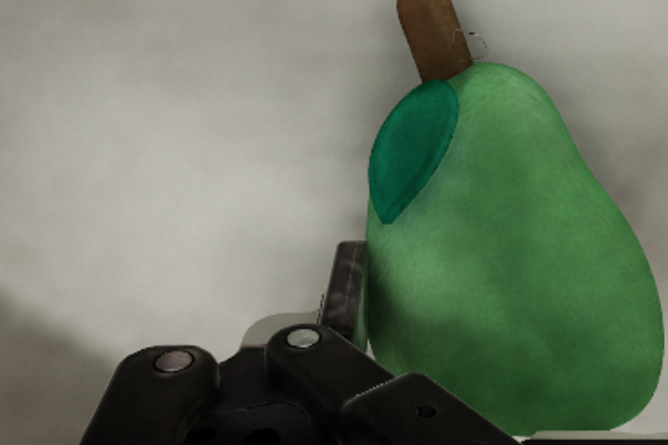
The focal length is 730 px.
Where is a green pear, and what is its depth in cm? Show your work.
Location: (473, 313)
Edge pixels: (511, 67), (517, 435)
Size in the image = √((517 − 511)² + (435 − 67)²) = 368 px
True size ≈ 7.3 cm
Depth = focal length × true size ÷ size in the image = 730 × 7.3 ÷ 368 = 14.5 cm
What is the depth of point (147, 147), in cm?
17.1
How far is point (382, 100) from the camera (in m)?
0.170
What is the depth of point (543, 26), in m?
0.165
